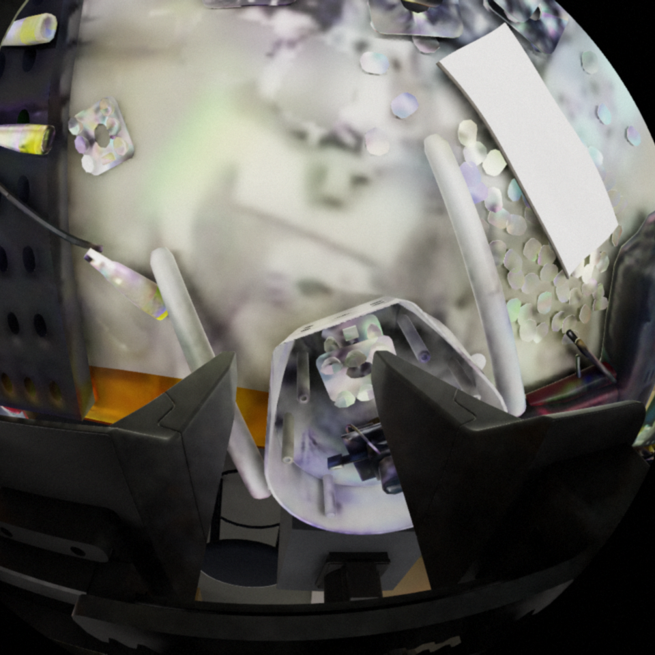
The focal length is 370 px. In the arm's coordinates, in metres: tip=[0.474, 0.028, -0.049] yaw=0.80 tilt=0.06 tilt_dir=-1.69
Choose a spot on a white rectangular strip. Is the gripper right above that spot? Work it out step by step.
White rectangular strip: at (512, 123)
Going straight down, the gripper lands at: (304, 336)
Gap right in the image ≈ 0.102 m
Gap up in the image ≈ 0.090 m
Image right, in the arm's axes = (cos(yaw), sin(yaw)) = (cos(0.80), sin(0.80)) = (0.697, 0.717)
Image up, in the arm's axes = (-sin(yaw), cos(yaw)) = (-0.717, 0.697)
Move = gap right · image right + gap up · image up = 0.102 · (0.697, 0.717) + 0.090 · (-0.717, 0.697) = (0.007, 0.136) m
New position = tip + move = (0.474, 0.028) + (0.007, 0.136) = (0.481, 0.164) m
Length of the move = √(0.007² + 0.136²) = 0.136 m
Lined up (within 0.02 m)? 0.136 ≥ 0.02, so no
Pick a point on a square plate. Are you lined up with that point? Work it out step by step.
Square plate: at (381, 10)
Going straight down, the gripper lands at: (304, 336)
Gap right in the image ≈ 0.035 m
Gap up in the image ≈ 0.137 m
Image right, in the arm's axes = (cos(yaw), sin(yaw)) = (cos(0.80), sin(0.80)) = (0.697, 0.717)
Image up, in the arm's axes = (-sin(yaw), cos(yaw)) = (-0.717, 0.697)
Move = gap right · image right + gap up · image up = 0.035 · (0.697, 0.717) + 0.137 · (-0.717, 0.697) = (-0.074, 0.121) m
New position = tip + move = (0.474, 0.028) + (-0.074, 0.121) = (0.400, 0.149) m
Length of the move = √((-0.074)² + 0.121²) = 0.142 m
Lined up (within 0.02 m)? 0.142 ≥ 0.02, so no
